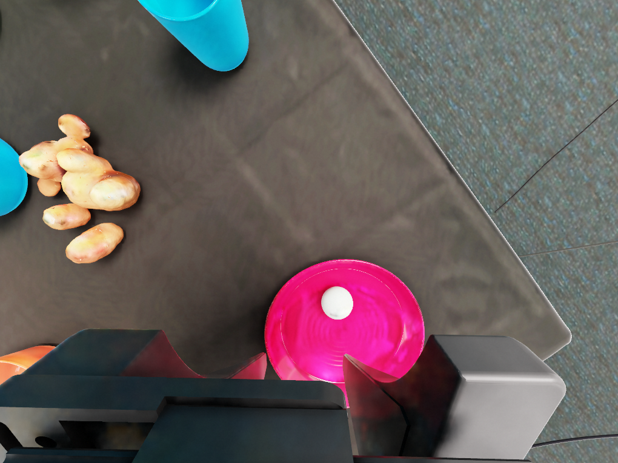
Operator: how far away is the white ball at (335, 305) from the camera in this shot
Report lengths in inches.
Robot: 9.0 inches
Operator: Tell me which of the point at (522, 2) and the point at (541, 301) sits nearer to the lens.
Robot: the point at (541, 301)
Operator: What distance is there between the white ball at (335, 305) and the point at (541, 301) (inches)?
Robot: 10.3 inches
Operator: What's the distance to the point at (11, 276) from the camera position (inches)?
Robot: 10.6 inches
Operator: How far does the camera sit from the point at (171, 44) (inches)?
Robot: 9.2 inches
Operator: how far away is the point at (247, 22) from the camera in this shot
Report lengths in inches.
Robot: 9.0 inches
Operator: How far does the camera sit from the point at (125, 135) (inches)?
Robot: 9.7 inches
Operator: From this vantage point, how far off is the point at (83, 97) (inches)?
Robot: 9.5 inches
